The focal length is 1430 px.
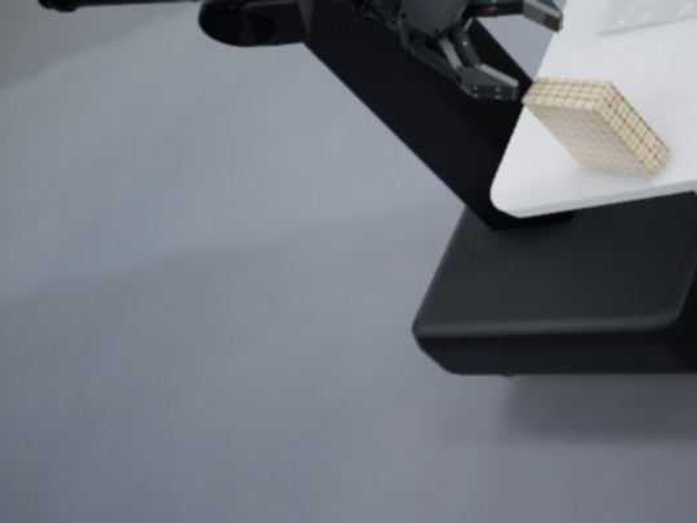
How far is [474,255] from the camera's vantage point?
2409 mm

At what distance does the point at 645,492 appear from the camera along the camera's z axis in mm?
2160

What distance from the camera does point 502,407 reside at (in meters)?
2.494

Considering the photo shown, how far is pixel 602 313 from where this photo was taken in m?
2.111

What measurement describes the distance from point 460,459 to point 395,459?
0.538ft

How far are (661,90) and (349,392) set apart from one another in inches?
61.27

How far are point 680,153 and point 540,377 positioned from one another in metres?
1.227

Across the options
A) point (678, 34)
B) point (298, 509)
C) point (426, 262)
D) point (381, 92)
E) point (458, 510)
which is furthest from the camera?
point (426, 262)

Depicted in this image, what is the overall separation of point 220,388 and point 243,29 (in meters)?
1.914

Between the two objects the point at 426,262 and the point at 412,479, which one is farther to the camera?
the point at 426,262

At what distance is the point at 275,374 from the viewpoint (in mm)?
3049

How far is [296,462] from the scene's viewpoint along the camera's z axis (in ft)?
9.220

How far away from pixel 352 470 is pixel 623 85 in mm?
1415

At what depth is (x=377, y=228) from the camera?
3123mm

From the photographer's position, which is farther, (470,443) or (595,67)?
(470,443)

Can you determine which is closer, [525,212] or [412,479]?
[525,212]

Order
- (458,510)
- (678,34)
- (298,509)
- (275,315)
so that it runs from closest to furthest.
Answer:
(678,34)
(458,510)
(298,509)
(275,315)

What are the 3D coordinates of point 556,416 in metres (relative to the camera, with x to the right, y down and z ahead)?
(0.348, 0.259, 2.389)

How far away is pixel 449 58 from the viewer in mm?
1275

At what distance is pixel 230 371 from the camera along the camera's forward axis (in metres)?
3.178

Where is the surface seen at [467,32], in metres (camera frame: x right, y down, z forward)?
(0.179, -0.346, 2.156)

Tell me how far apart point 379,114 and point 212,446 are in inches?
42.18

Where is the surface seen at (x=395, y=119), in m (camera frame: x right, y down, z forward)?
(0.074, -0.222, 2.238)
